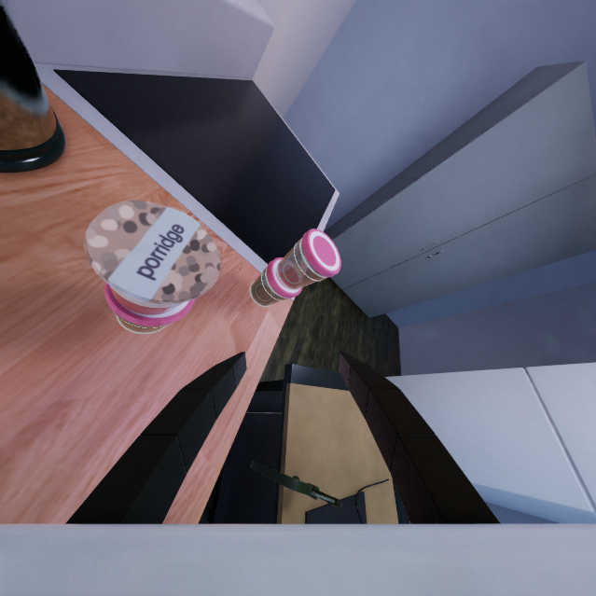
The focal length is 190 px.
- the jar @ (x=295, y=272) depth from viewpoint: 31.0 cm
- the surface at (x=8, y=414) camera distance: 18.0 cm
- nearest pick (the surface at (x=436, y=560), the surface at (x=558, y=505)): the surface at (x=436, y=560)
- distance from camera to the surface at (x=362, y=258): 196.5 cm
